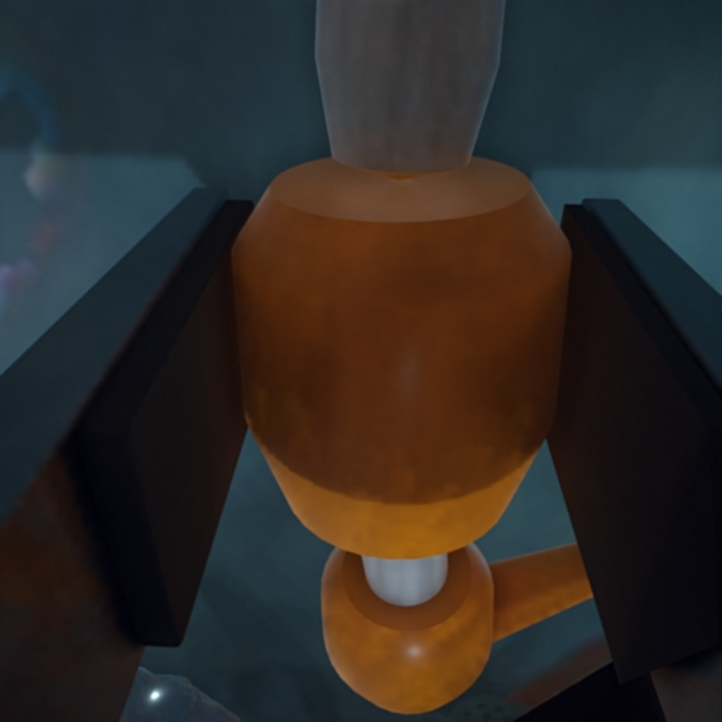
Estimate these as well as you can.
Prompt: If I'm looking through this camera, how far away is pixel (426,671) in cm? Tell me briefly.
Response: The depth at pixel (426,671) is 8.5 cm.

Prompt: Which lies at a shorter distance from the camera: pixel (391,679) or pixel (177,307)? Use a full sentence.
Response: In the depth comparison of pixel (391,679) and pixel (177,307), the closer one is pixel (177,307).

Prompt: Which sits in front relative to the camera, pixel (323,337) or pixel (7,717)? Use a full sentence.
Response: Of pixel (323,337) and pixel (7,717), the one in front from the camera's view is pixel (7,717).

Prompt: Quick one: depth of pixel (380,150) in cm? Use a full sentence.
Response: From where the picture was taken, pixel (380,150) is about 5.3 cm away.

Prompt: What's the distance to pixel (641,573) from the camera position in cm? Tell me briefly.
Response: The range from the camera to pixel (641,573) is 4.5 cm.

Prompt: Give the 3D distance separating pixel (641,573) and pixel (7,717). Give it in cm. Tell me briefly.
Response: The distance separating pixel (641,573) and pixel (7,717) is roughly 4.0 cm.

